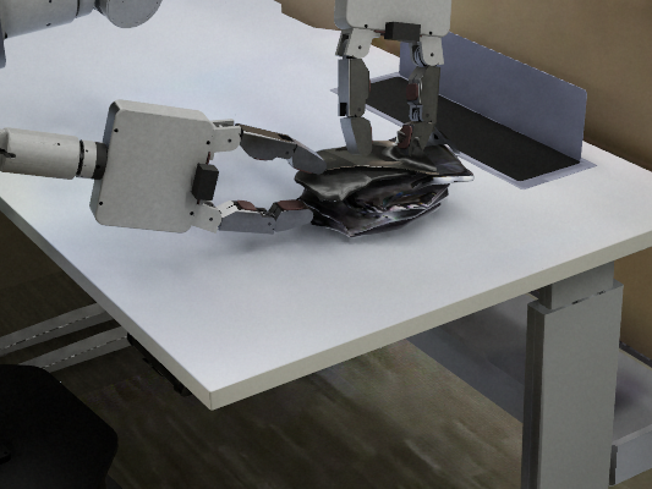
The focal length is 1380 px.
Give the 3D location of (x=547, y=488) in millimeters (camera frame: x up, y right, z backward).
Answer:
(-348, 316, -1975)

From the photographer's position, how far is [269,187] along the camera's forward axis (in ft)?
6.530

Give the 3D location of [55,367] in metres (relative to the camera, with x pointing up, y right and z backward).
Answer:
(-0.267, -0.587, -2.993)

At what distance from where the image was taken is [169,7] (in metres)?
2.778

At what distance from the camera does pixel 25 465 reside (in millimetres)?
2263

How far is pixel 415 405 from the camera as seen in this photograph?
2854mm

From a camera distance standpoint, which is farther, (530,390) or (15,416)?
(15,416)

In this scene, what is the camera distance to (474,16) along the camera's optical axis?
7.573 feet

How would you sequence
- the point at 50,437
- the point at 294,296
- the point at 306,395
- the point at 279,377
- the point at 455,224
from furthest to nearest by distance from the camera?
1. the point at 306,395
2. the point at 50,437
3. the point at 455,224
4. the point at 294,296
5. the point at 279,377

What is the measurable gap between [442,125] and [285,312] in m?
0.619

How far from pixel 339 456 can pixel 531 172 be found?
0.913 m

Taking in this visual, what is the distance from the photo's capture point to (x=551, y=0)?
213.1 centimetres

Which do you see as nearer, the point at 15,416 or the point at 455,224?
the point at 455,224

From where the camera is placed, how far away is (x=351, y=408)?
9.349ft

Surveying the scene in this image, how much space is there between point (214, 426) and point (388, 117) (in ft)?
2.921

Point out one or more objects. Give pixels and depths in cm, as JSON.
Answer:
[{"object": "trash bag", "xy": [335, 180], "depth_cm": 181.0}]

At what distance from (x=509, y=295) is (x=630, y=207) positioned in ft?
0.906

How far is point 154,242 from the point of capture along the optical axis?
6.055 ft
